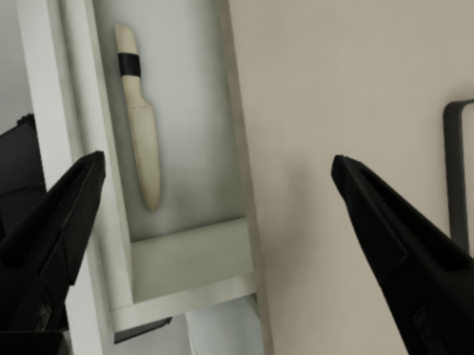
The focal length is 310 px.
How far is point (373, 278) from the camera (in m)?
0.201
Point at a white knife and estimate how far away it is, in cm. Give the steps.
Location: (137, 114)
Opposite edges: (125, 26), (157, 207)
Apparent size = sqrt((157 - 125)^2 + (207 - 26)^2) = 184 px
True size: about 19.9 cm
Depth = focal length * true size / apparent size = 310 * 19.9 / 184 = 33.5 cm
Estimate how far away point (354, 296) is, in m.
0.198
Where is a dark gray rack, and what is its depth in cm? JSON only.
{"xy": [454, 111], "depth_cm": 20.2}
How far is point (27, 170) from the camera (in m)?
0.621
